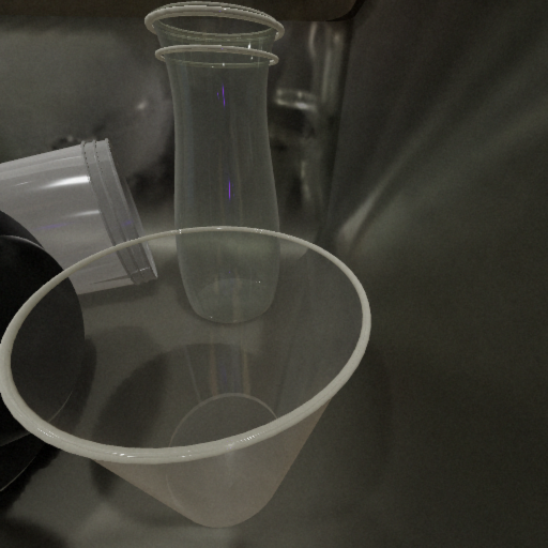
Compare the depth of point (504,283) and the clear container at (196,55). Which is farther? clear container at (196,55)
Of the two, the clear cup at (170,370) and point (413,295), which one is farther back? clear cup at (170,370)
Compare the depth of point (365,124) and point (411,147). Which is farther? point (365,124)
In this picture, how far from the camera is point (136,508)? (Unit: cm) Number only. 9.3
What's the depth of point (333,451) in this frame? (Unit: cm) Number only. 10.1
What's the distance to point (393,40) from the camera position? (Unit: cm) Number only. 9.7
